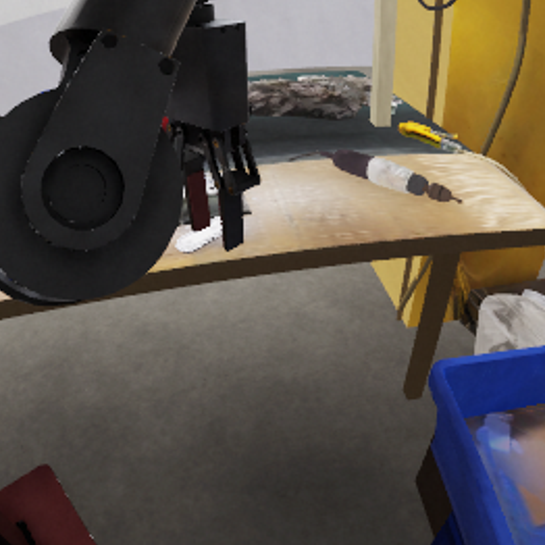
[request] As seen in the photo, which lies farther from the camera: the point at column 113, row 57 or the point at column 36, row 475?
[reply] The point at column 36, row 475.
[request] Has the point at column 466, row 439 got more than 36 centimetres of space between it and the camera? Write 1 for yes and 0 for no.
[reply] 1
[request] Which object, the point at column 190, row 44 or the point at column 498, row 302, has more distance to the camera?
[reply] The point at column 498, row 302.
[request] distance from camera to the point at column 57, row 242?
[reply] 12.6 centimetres.
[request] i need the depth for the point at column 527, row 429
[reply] 74.5 centimetres.
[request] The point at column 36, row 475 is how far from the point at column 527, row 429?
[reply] 121.5 centimetres.
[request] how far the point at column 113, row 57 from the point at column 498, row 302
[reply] 134.4 centimetres.
